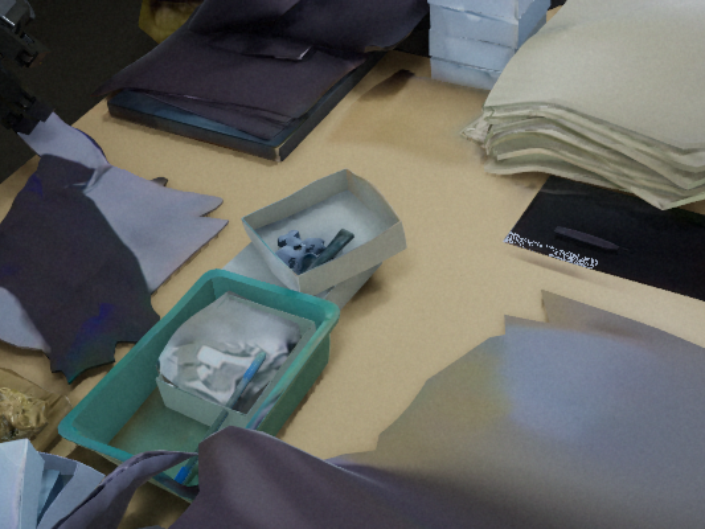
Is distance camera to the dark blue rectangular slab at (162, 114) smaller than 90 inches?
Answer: Yes
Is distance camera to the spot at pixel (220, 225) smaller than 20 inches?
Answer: No
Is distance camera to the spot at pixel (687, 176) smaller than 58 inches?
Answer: Yes
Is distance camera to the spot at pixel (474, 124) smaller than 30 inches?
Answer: No
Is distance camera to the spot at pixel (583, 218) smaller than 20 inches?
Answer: No
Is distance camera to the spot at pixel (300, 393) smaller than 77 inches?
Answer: Yes
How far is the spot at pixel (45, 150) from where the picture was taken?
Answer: 47.9 inches
